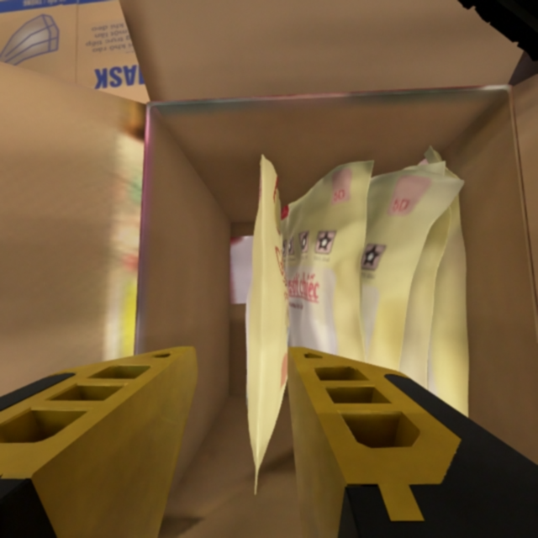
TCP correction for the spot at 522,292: 5 in right, 0 in up
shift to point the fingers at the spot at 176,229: 2 in left, 1 in up
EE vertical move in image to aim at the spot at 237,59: up
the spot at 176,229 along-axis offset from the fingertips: 3 in
